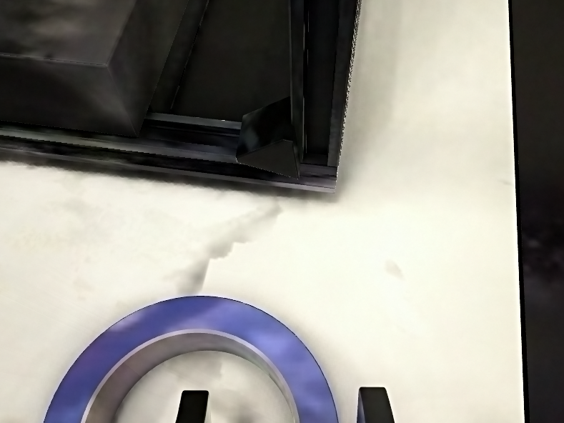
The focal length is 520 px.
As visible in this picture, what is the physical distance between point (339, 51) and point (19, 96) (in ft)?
0.453

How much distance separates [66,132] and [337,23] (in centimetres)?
13.7

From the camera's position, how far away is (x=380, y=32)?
0.306 metres

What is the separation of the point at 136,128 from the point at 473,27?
0.205m

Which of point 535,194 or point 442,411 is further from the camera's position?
point 535,194

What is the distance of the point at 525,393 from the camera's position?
20.2 cm

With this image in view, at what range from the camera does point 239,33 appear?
292mm

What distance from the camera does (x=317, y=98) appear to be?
19.3 cm

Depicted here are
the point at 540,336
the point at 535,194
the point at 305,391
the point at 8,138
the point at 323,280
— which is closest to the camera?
the point at 305,391

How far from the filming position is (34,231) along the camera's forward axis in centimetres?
24.5

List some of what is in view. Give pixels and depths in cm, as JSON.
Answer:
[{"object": "blue tape roll", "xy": [166, 326], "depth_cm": 19.3}]

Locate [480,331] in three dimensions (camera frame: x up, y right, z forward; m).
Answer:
(-0.050, 0.083, 0.215)

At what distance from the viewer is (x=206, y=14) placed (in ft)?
0.988

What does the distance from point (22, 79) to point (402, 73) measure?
0.624 feet

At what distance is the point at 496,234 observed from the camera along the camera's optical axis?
23.7cm

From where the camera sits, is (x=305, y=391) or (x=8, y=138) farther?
(x=8, y=138)

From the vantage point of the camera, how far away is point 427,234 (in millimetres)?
238

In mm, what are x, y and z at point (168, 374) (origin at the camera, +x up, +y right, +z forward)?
(-67, -46, 210)
